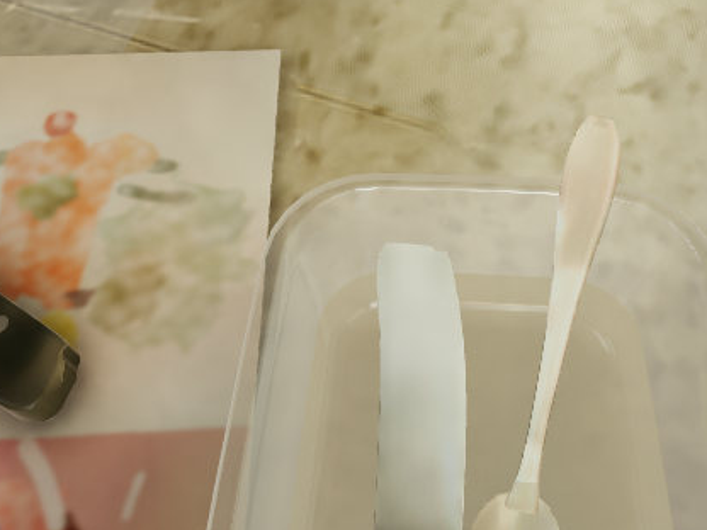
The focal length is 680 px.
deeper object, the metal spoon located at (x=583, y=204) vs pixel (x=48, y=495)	pixel (x=48, y=495)
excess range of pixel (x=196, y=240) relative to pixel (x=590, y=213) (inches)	2.5
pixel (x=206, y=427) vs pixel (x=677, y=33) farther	pixel (x=677, y=33)
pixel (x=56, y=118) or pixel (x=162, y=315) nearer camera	pixel (x=162, y=315)
